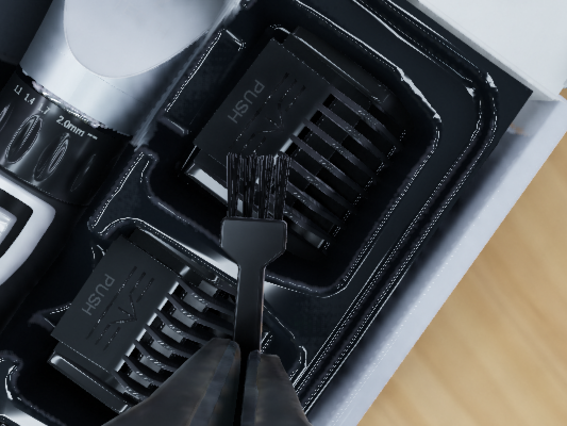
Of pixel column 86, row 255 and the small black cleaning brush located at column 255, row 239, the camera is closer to the small black cleaning brush located at column 255, row 239.
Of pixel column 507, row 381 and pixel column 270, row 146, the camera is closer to pixel column 270, row 146.
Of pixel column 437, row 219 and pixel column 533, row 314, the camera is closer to pixel column 437, row 219.
